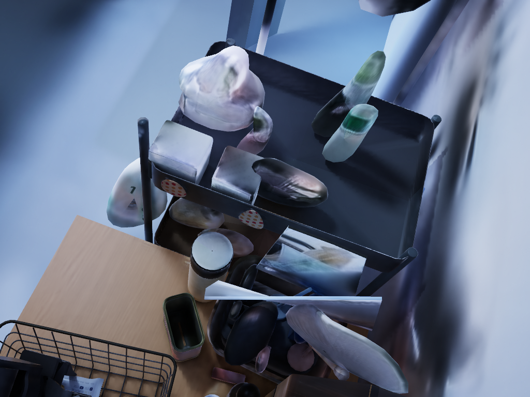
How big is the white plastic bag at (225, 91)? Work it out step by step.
Actual span ≈ 13.7 cm
Endpoints: (181, 109), (259, 78)
Apparent span = √((259 - 181)² + (109 - 78)²) = 84 px
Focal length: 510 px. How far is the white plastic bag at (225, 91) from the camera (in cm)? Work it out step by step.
Depth = focal length × actual span / apparent span = 510 × 13.7 / 84 = 83.2 cm
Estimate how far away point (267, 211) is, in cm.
78.0
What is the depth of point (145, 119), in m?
0.742
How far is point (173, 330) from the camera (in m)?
0.941
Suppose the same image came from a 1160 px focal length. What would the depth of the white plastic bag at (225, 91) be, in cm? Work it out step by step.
Depth = focal length × actual span / apparent span = 1160 × 13.7 / 84 = 189.2 cm
